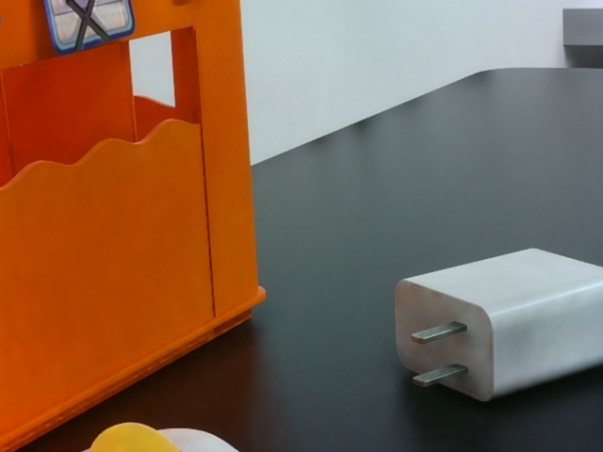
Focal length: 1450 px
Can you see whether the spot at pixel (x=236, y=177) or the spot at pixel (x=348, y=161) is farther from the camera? the spot at pixel (x=348, y=161)
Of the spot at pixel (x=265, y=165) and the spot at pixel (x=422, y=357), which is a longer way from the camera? the spot at pixel (x=265, y=165)
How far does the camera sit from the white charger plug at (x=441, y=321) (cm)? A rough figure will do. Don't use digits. forty-one centimetres
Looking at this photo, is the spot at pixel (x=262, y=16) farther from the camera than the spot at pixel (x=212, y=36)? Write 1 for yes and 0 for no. 1
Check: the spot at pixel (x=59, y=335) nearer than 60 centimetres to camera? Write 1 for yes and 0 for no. 1
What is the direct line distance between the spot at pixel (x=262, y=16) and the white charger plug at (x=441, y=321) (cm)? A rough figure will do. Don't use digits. thirty-six centimetres
